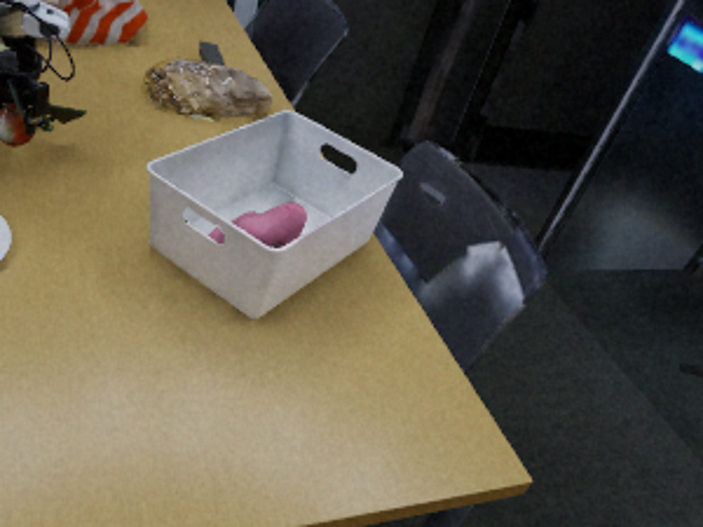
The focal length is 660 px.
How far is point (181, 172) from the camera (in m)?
1.081
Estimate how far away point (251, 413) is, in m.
0.892
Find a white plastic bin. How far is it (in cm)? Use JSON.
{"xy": [254, 268], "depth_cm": 95.0}
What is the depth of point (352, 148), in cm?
119.4
